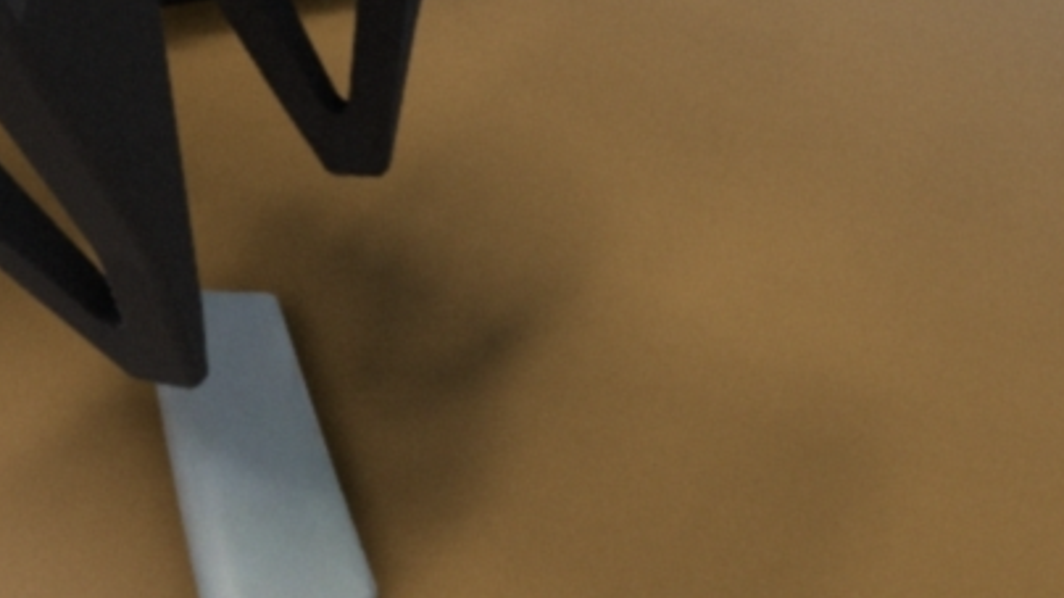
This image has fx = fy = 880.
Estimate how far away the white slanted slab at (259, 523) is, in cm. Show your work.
Real size ≈ 2.9 cm
Opposite edges: (187, 540), (344, 504)
Apparent size = √((344 − 187)² + (540 − 504)²) = 161 px
Depth = focal length × real size / apparent size = 880 × 2.9 / 161 = 15.9 cm
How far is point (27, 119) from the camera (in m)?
0.089
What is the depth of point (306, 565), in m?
0.161
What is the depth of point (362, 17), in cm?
16.3
